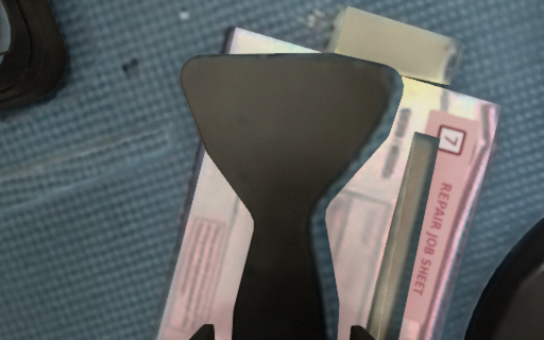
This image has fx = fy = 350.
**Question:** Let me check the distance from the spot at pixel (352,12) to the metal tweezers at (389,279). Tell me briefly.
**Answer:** Somewhere around 3.7 inches.

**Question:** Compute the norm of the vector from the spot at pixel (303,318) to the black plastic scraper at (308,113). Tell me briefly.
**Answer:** ~2.2 inches

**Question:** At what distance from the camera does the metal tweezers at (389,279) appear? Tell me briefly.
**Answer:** Estimated at 5.0 inches.

